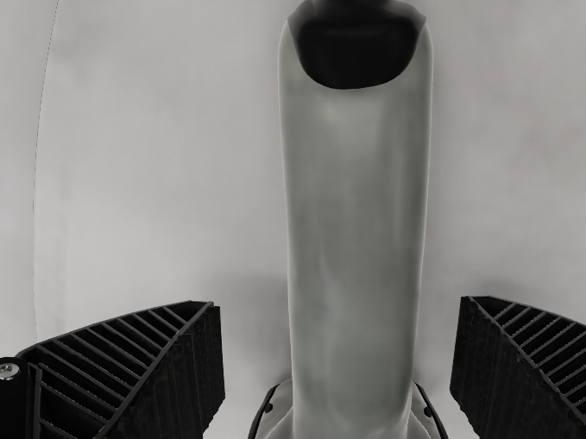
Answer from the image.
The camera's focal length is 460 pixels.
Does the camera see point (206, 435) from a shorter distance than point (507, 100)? No
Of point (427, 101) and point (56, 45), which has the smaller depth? Point (427, 101)
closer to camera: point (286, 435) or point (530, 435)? Point (530, 435)
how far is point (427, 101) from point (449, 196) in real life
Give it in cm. 7cm
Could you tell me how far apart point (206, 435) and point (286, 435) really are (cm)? 11cm
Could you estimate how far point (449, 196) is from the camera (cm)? 14cm
